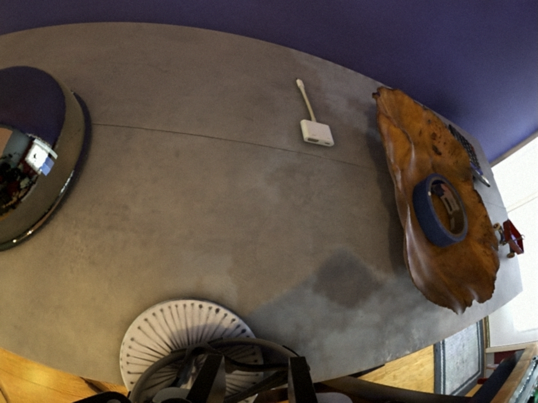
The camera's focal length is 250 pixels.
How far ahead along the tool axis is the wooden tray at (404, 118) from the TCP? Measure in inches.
7.7 inches
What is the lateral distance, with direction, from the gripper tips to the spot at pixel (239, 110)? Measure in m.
Left: 0.026 metres
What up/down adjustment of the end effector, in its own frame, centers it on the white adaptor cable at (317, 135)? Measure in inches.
Up: 6.7 inches
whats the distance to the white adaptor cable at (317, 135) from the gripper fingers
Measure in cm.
23.4 centimetres
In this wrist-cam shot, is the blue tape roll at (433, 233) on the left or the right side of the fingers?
Right
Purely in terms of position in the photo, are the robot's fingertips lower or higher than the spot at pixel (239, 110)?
Lower
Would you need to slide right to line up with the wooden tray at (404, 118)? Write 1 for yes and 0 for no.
1
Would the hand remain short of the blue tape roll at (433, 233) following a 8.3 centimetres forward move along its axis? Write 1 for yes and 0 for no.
1
